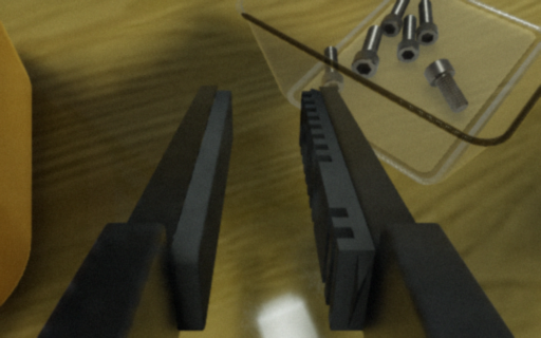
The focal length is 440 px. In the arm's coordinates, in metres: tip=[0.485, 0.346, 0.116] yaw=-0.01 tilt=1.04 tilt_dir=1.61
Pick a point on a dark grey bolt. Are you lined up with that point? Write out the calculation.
Dark grey bolt: at (429, 29)
Spot straight below the gripper: (283, 251)
Error right in the picture: about 0.070 m
Error up in the picture: about 0.102 m
Picture right, in the arm's axes = (cos(yaw), sin(yaw)) = (cos(-0.01), sin(-0.01)) = (1.000, -0.010)
Picture up, in the arm's axes = (-sin(yaw), cos(yaw)) = (0.010, 1.000)
Move = error right * picture right + error up * picture up = 0.070 * (1.000, -0.010) + 0.102 * (0.010, 1.000) = (0.071, 0.101) m
New position = tip + move = (0.485, 0.346) + (0.071, 0.101) = (0.556, 0.447) m
Distance to move = sqrt(0.071^2 + 0.101^2) = 0.123 m
Lined up (within 0.02 m)? 0.123 >= 0.02, so no
